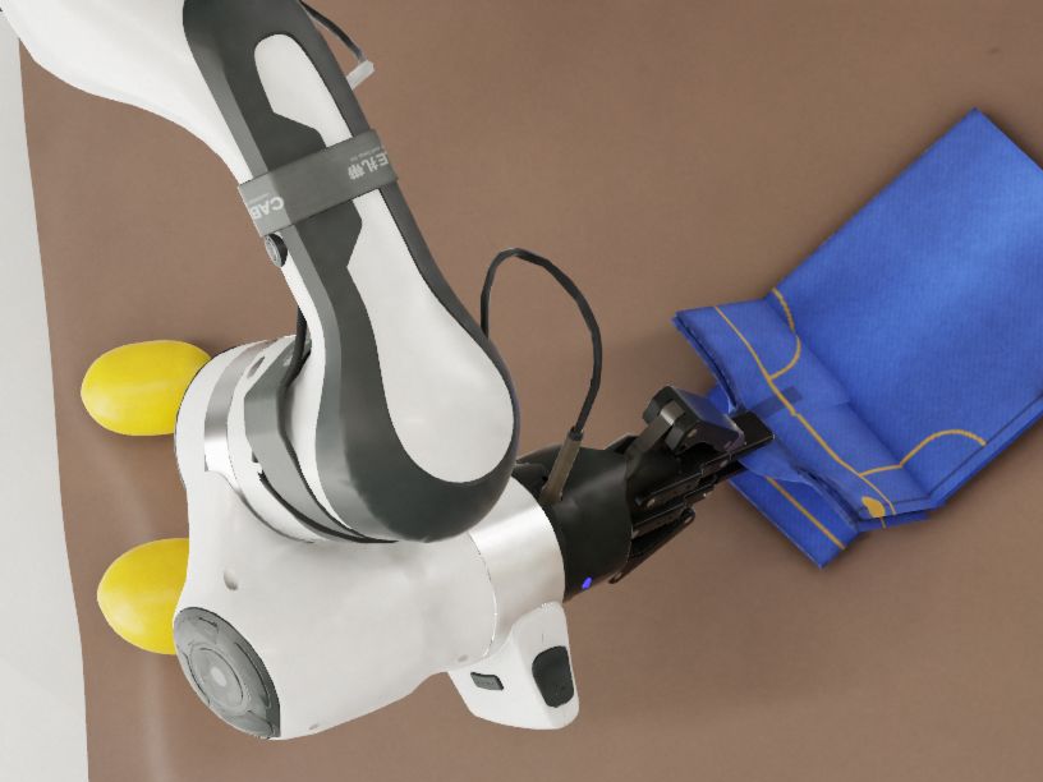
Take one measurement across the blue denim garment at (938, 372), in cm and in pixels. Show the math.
Physical span ~ 16.2 cm
Endpoints: (839, 228), (995, 456)
Span in pixels = sqrt((995 - 839)**2 + (456 - 228)**2) = 276 px
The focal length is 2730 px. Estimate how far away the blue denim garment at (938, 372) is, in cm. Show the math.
Distance = focal length * physical span / span in pixels = 2730 * 16.2 / 276 = 160.2 cm
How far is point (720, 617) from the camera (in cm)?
151.9
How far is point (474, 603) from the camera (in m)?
1.279
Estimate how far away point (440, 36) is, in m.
1.670
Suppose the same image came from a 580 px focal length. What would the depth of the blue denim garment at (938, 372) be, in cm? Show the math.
Distance = focal length * physical span / span in pixels = 580 * 16.2 / 276 = 34.0 cm
